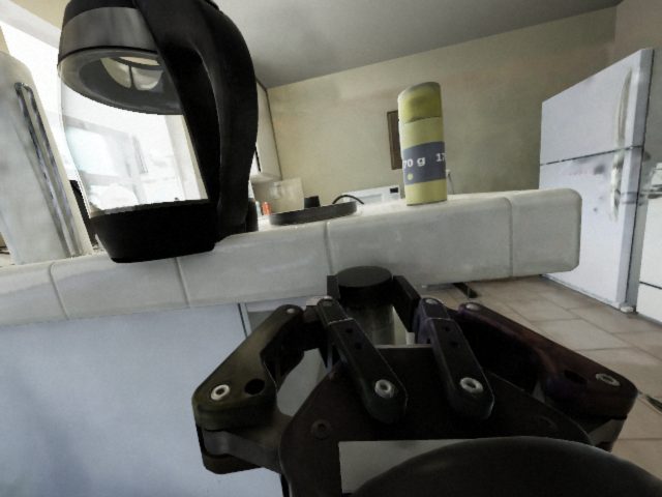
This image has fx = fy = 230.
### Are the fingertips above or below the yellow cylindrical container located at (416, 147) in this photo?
below

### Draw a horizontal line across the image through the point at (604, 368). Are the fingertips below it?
no

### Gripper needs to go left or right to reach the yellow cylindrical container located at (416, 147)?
right

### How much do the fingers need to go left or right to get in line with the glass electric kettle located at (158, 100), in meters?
left: 0.162

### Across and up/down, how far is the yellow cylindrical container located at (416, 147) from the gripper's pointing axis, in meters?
right: 0.094 / up: 0.115

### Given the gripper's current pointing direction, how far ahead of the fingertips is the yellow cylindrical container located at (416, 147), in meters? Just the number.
0.170

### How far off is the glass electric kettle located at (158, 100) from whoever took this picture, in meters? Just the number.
0.191

